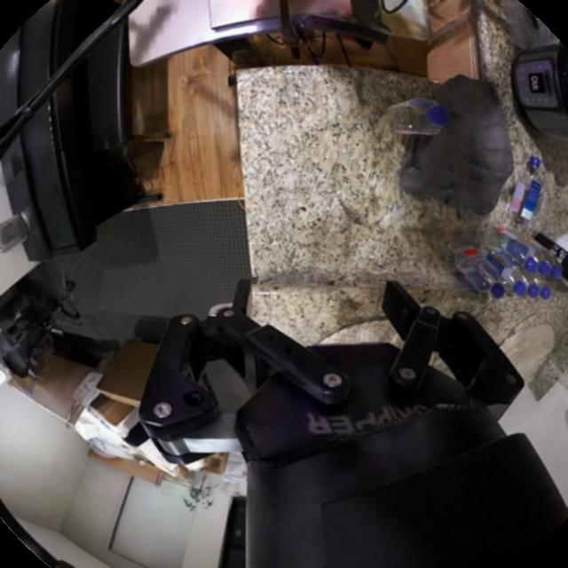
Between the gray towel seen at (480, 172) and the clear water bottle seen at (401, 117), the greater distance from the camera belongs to the gray towel.
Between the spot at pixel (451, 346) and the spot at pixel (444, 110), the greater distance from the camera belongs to the spot at pixel (444, 110).
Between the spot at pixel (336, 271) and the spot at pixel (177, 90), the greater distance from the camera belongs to the spot at pixel (177, 90).
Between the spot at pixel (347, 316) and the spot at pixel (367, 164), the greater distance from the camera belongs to the spot at pixel (347, 316).
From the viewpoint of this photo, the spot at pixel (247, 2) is 0.269 metres away.
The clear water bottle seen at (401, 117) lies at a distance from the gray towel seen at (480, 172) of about 0.247 metres.
